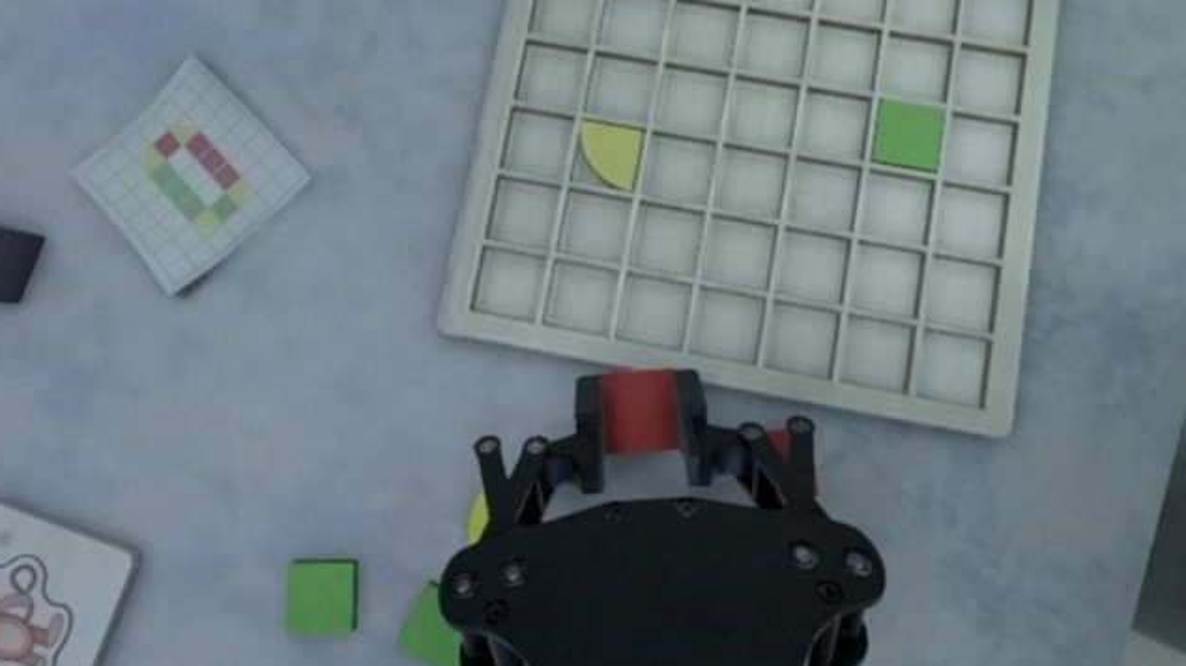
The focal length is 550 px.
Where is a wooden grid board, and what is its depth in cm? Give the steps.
Position in the image: (758, 45)
Endpoints: (492, 69), (1039, 173)
Span in pixels = √((1039 - 492)² + (173 - 69)²) = 557 px
Real span ≈ 22.4 cm
Distance = focal length · real span / span in pixels = 550 · 22.4 / 557 = 22.1 cm
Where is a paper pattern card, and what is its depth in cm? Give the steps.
Position in the image: (188, 210)
Endpoints: (125, 233), (253, 114)
Span in pixels = √((253 - 125)² + (233 - 114)²) = 175 px
Real span ≈ 7.2 cm
Distance = focal length · real span / span in pixels = 550 · 7.2 / 175 = 22.6 cm
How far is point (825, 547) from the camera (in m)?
0.114
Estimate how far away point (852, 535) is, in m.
0.116
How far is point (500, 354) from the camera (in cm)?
22.2
